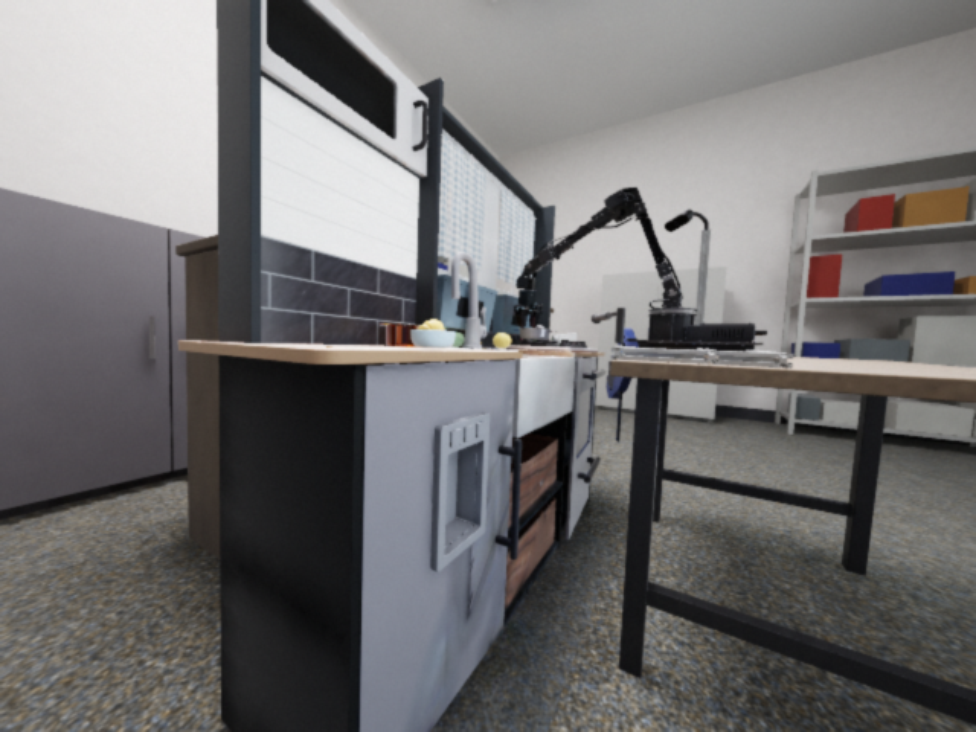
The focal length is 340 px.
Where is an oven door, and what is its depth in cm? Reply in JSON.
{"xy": [581, 435], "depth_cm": 105.5}
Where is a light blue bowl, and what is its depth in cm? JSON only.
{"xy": [444, 337], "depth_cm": 55.7}
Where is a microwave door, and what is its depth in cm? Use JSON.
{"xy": [327, 80], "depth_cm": 50.0}
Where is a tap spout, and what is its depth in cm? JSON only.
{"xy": [465, 260], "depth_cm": 80.1}
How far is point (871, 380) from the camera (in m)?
0.405
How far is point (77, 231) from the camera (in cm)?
100.2
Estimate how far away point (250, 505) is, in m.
0.422
